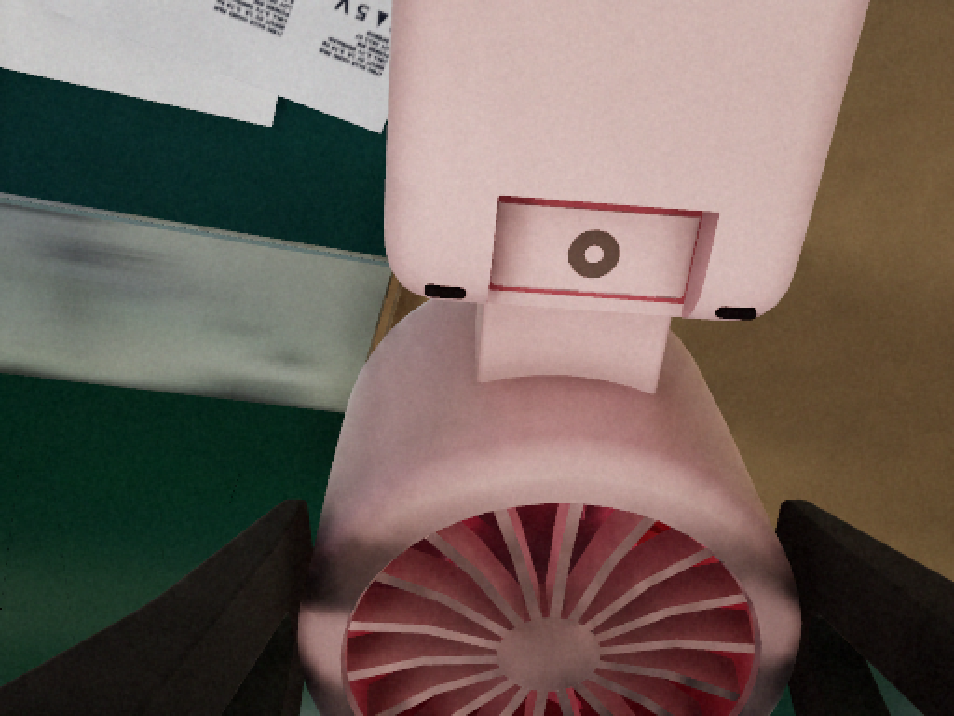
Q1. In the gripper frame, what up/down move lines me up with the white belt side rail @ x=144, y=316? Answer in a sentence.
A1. Move the gripper 1.2 in down.

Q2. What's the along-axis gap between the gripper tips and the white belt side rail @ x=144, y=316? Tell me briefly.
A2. Around 5.0 in to go.

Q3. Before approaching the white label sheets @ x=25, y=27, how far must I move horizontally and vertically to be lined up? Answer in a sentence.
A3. Translate 4.2 in left and 1.8 in up.

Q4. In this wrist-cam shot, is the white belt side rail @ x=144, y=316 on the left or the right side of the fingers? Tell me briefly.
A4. Left, judging by the image.

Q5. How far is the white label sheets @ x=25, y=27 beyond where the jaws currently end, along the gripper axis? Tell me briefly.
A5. 4.5 in.

